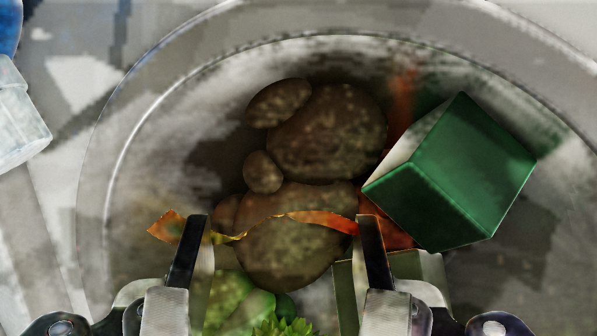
Operator: By how much, and which way, is the point at 218,147 off to the side of the gripper?
a: 2 cm left b: 2 cm right
Robot: a
Operator: For alignment with the point at 240,104, how should the TCP move sideways and vertically in the tool frame?
a: 1 cm left, then 4 cm up b: 1 cm left, then 4 cm down
Robot: a
Operator: How deep is the point at 235,115 relative to the fingertips, in the gripper's pointing direction, in cm? No need to be exact.
Robot: 2 cm
Operator: Report the horizontal and vertical correction that brings the gripper in line with the point at 235,115.
a: 1 cm left, then 3 cm down b: 1 cm left, then 3 cm up
Robot: b
Operator: What forward advance puts the fingertips level with the point at 218,147, in cm? No need to be exact.
Robot: 2 cm
